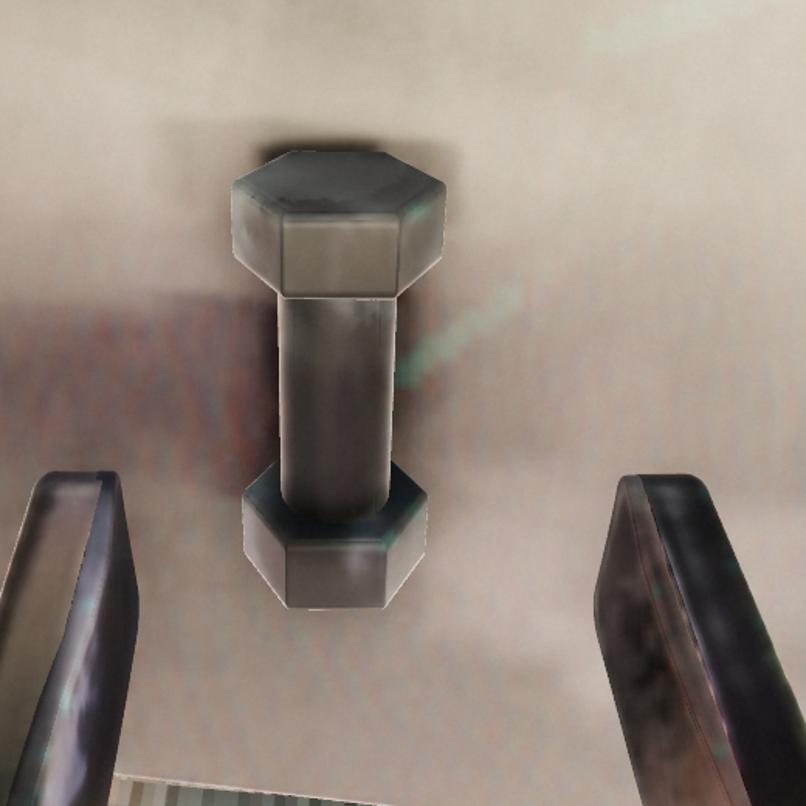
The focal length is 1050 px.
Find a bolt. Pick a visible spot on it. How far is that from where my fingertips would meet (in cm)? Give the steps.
Where the fingertips would meet: pixel (367, 517), depth ≈ 10.4 cm
Bolt: pixel (365, 210), depth ≈ 9.9 cm
Forward = object depth − fingertip depth = 9.9 − 10.4 = -0.5 cm
Right of the fingertips ≈ 0.0 cm
Down from the fingertips ≈ -3.0 cm
Straight-line distance = √(forward² + right² + down²) = √((-0.5)² + 0.0² + (-3.0)²) = 3.0 cm
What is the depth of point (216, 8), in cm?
10.9
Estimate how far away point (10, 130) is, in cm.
11.5
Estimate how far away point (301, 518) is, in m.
0.119
